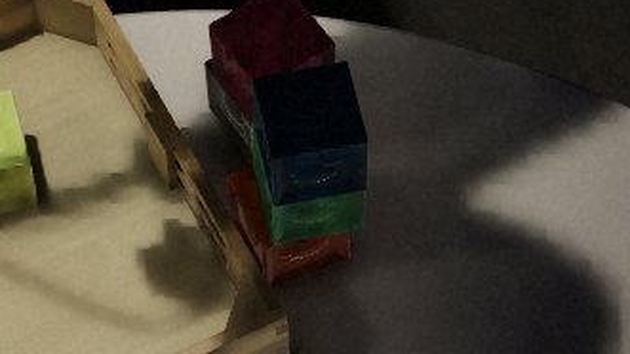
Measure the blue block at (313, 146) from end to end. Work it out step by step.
Physical size ~ 7.4 cm
Opposite edges: (299, 70), (323, 197)
Size in the image = sqrt((323 - 299)**2 + (197 - 70)**2) = 129 px
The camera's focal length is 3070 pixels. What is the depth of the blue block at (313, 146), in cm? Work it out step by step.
Depth = focal length * physical size / size in the image = 3070 * 7.4 / 129 = 176.1 cm
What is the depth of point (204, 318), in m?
1.805
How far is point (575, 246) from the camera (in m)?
1.808
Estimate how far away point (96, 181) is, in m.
1.864
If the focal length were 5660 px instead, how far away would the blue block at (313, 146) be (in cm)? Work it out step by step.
Depth = focal length * physical size / size in the image = 5660 * 7.4 / 129 = 324.7 cm
